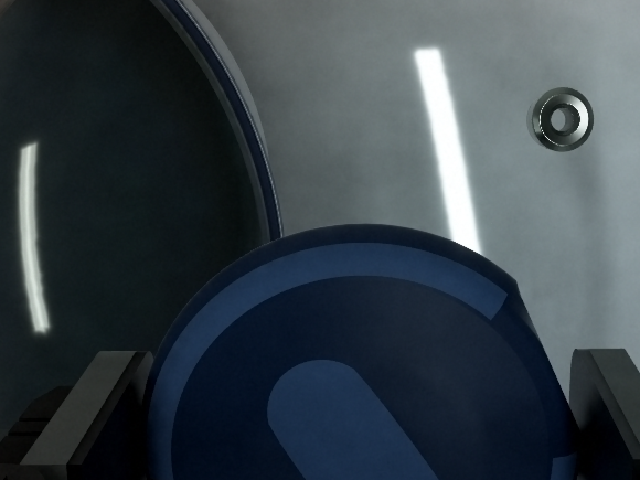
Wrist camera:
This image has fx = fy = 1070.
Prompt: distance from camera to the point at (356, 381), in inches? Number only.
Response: 5.2

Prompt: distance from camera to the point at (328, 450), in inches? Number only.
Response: 5.3

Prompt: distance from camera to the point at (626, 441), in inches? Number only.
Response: 4.6

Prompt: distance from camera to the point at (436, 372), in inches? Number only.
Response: 5.2

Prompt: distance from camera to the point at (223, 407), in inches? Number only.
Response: 5.3

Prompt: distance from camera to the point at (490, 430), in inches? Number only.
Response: 5.3

